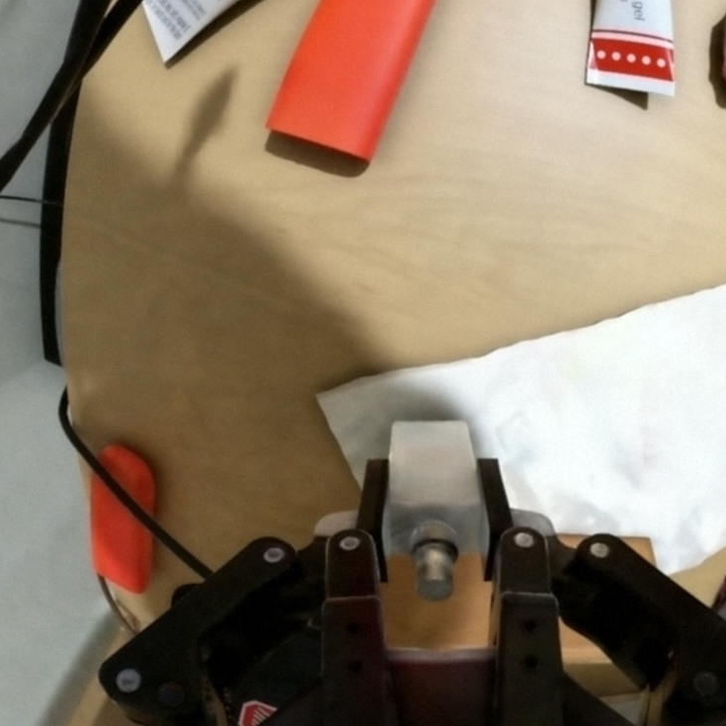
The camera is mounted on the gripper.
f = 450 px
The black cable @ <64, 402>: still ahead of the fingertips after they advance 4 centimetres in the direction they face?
yes
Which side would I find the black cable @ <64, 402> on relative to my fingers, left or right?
left
